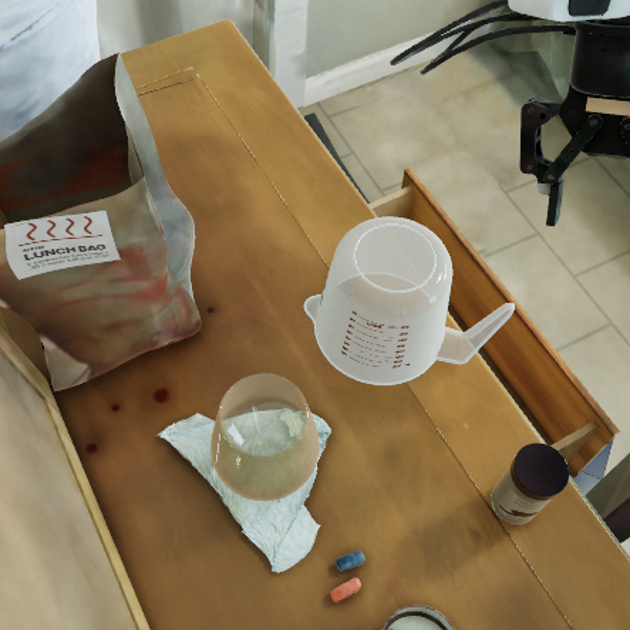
The depth of the clear plastic measuring jug at pixel (366, 305) is 66.0cm.
The camera sees the point at (625, 617) at a depth of 65.0cm.
In this photo, of the clear stemless drinking glass at pixel (263, 420) and the brown paper bag at pixel (110, 214), the more distant one is the clear stemless drinking glass.
When the point at (565, 434) and the point at (252, 629) are compared by camera distance, the farther is the point at (565, 434).
As the crow flies, the brown paper bag at pixel (110, 214) to the clear stemless drinking glass at pixel (263, 420) is 25.4cm.
